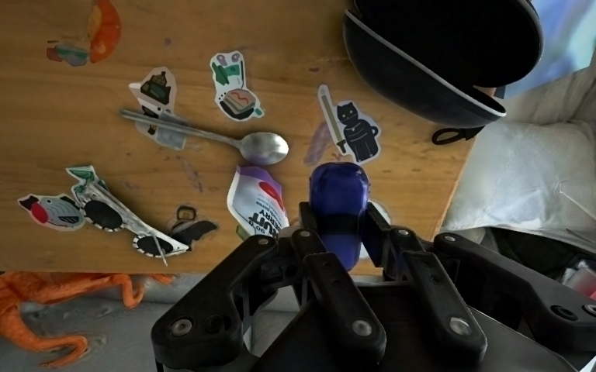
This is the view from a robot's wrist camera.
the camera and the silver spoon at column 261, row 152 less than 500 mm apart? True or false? True.
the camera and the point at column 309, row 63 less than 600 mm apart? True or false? True.
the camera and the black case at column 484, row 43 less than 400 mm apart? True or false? True.
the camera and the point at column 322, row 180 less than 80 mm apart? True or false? False.
